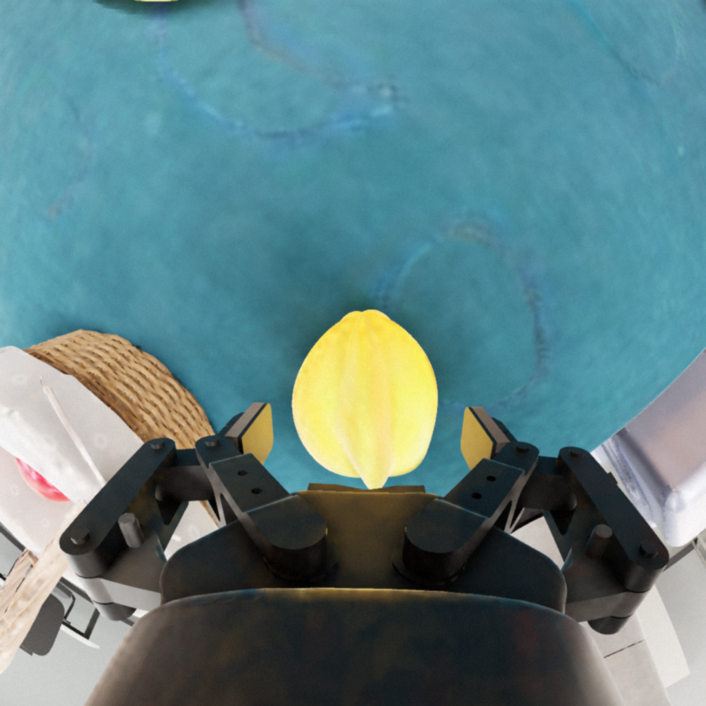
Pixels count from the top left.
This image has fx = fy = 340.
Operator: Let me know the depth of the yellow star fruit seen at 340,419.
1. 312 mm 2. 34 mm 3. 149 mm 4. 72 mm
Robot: 3
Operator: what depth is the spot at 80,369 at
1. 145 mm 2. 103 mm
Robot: 1
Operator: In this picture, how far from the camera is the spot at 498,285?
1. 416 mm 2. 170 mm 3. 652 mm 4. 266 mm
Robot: 2
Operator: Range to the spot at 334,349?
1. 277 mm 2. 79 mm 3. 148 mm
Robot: 3
